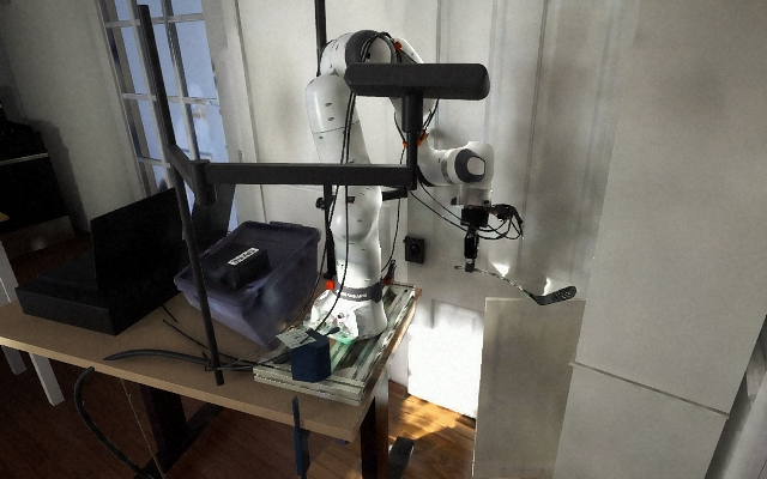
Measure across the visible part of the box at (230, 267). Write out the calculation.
Real size ≈ 16.3 cm
Endpoints: (209, 280), (265, 249)
Size in the image = √((265 − 209)² + (280 − 249)²) = 64 px
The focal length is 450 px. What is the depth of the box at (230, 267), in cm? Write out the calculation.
Distance = focal length × real size / size in the image = 450 × 16.3 / 64 = 114.6 cm
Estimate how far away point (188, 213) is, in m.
0.893
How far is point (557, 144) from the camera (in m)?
1.402
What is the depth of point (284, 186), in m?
2.204
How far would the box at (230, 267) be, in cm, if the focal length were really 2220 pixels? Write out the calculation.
Distance = focal length × real size / size in the image = 2220 × 16.3 / 64 = 565.4 cm
